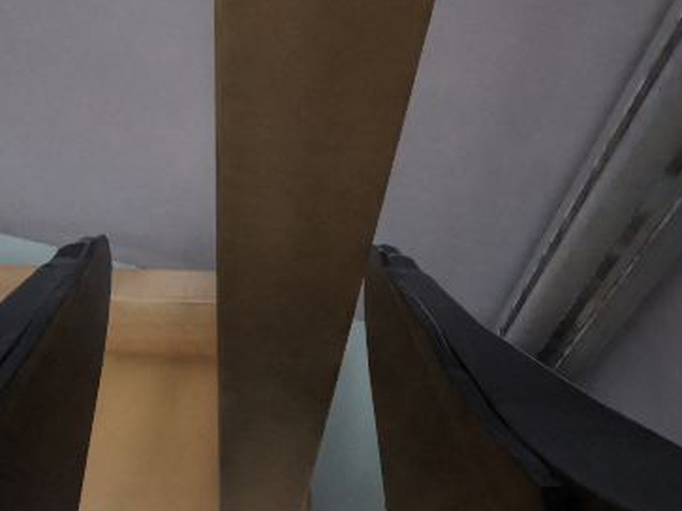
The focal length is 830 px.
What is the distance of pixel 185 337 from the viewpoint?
1.158 feet

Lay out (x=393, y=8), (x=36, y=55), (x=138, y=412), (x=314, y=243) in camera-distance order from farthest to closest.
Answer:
(x=138, y=412)
(x=36, y=55)
(x=314, y=243)
(x=393, y=8)

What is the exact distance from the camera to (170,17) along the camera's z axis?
263 millimetres

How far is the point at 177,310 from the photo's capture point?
13.16 inches

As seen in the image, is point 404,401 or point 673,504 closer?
point 673,504

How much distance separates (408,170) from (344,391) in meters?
0.12

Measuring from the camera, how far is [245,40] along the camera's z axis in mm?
59

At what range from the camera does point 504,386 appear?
91 millimetres

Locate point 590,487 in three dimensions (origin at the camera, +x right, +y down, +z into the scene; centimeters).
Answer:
(1.8, 1.7, 6.5)

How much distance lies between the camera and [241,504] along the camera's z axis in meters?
0.14

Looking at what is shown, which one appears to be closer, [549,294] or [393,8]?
[393,8]

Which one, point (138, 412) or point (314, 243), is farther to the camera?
point (138, 412)

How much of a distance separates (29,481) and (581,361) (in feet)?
0.85

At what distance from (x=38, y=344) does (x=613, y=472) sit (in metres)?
0.06

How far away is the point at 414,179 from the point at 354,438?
0.403ft

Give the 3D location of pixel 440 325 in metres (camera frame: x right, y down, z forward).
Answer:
(0.012, 0.009, 0.107)

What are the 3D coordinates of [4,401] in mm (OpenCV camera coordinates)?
(-34, 15, 82)

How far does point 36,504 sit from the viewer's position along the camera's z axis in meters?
0.10

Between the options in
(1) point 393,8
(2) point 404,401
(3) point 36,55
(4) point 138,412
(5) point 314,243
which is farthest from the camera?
(4) point 138,412

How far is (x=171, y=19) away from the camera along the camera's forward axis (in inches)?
10.39

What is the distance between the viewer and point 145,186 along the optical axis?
34.3 centimetres

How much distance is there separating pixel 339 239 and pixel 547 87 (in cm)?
19.5

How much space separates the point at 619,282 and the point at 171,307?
0.17m
